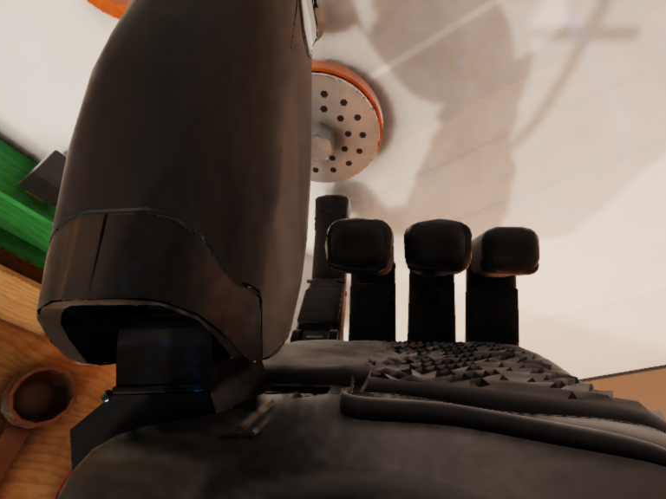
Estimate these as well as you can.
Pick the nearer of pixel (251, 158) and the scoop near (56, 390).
Pixel (251, 158)
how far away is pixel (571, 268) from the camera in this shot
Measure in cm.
22.4 cm
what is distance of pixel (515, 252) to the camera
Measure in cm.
9.4 cm
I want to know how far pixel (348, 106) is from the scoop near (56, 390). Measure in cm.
27.8 cm
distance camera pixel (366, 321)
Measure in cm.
13.1 cm
